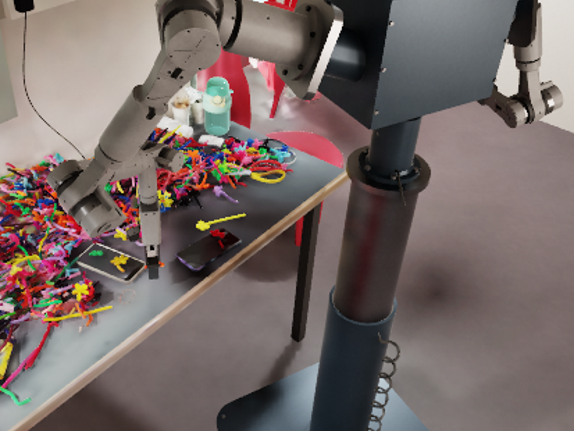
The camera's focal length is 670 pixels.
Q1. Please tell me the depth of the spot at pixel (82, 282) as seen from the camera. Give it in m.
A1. 1.58

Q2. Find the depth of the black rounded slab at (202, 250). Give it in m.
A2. 1.71

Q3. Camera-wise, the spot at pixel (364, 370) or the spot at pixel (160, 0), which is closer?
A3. spot at pixel (160, 0)

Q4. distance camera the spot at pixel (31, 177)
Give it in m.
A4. 1.81

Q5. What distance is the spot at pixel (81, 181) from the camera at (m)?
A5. 1.08

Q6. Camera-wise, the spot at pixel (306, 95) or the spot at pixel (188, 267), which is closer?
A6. spot at pixel (306, 95)

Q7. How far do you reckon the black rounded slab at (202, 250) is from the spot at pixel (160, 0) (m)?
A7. 0.87

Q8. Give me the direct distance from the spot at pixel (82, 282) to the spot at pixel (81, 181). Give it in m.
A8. 0.57

